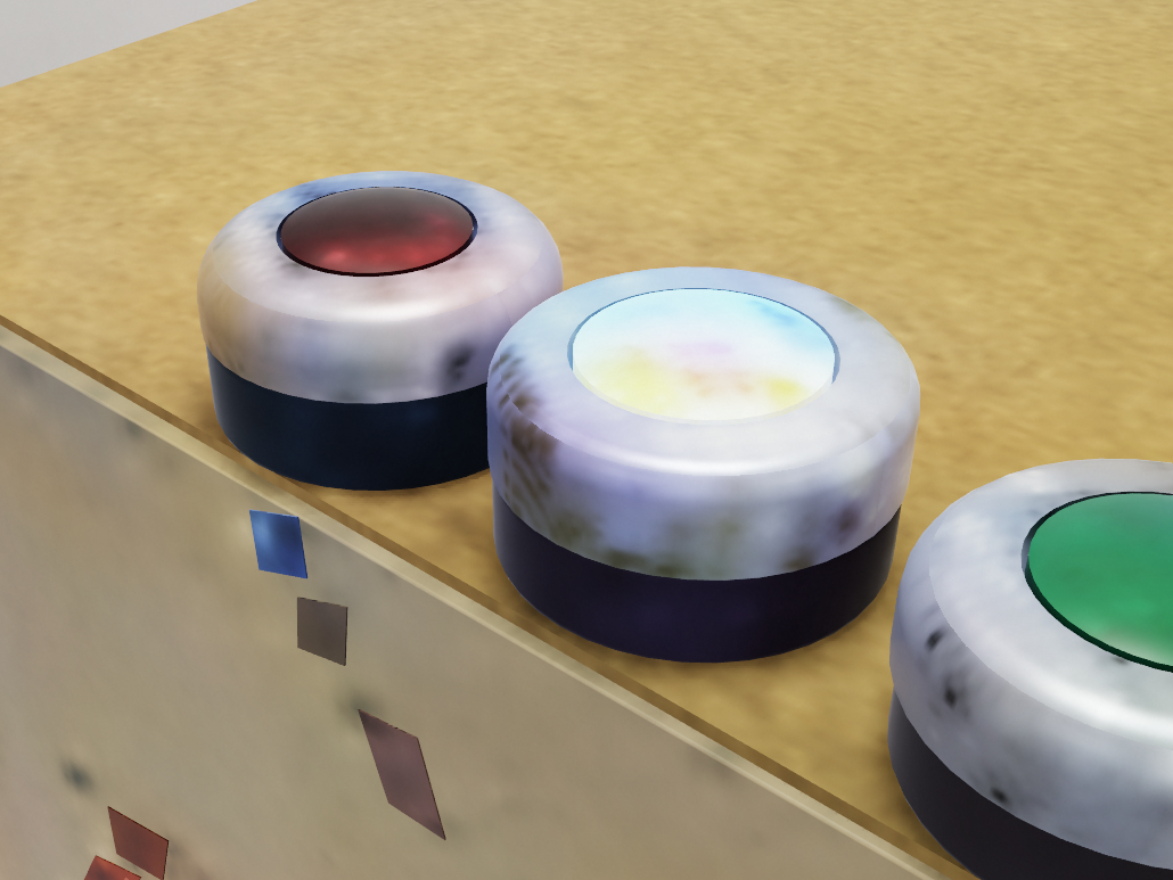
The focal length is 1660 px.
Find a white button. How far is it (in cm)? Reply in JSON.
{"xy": [795, 539], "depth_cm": 25.8}
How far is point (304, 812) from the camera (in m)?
0.370
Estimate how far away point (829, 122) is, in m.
0.462
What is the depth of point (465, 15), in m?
0.547
